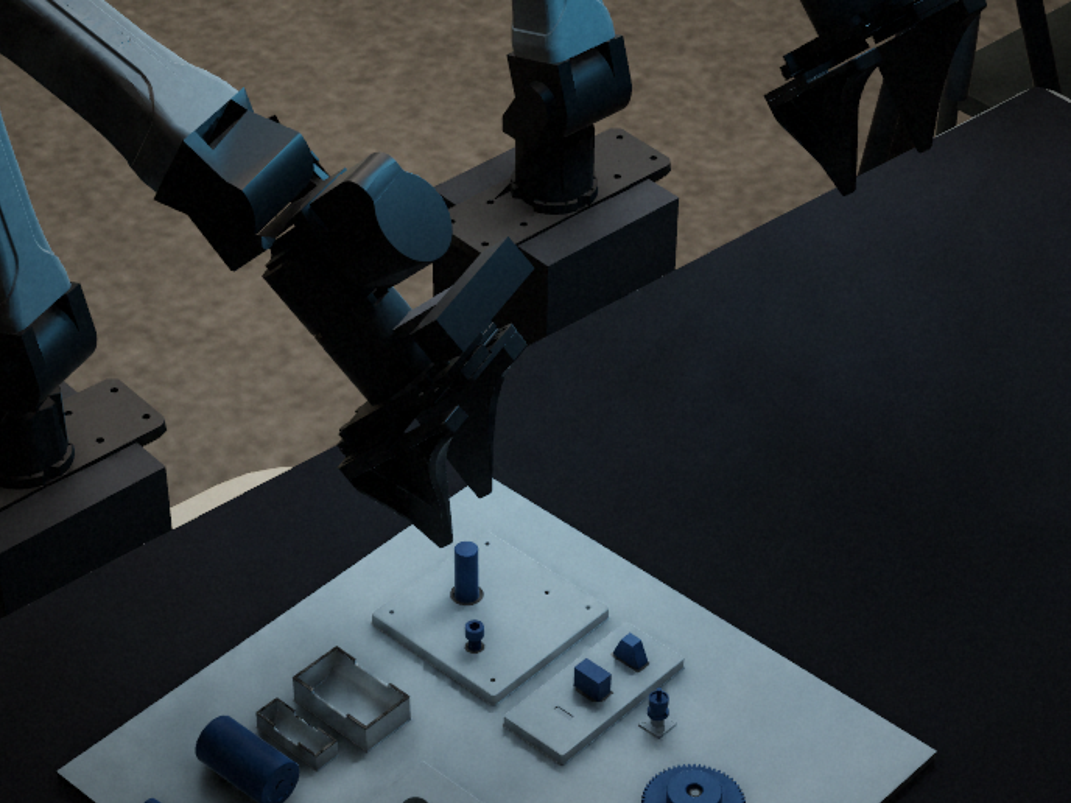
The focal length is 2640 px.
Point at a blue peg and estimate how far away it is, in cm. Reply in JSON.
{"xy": [466, 550], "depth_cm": 169.6}
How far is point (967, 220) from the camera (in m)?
2.067
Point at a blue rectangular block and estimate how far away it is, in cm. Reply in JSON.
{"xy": [598, 685], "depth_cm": 163.8}
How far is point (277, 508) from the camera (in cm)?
181.2
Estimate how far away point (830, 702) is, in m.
1.658
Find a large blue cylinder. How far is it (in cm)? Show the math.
Pixel: (246, 760)
Opposite edges: (203, 729), (291, 793)
Size in pixels = √((291 − 203)² + (793 − 729)²) = 109 px
True size ≈ 6.6 cm
Depth = focal length × true size / size in pixels = 2640 × 6.6 / 109 = 159.9 cm
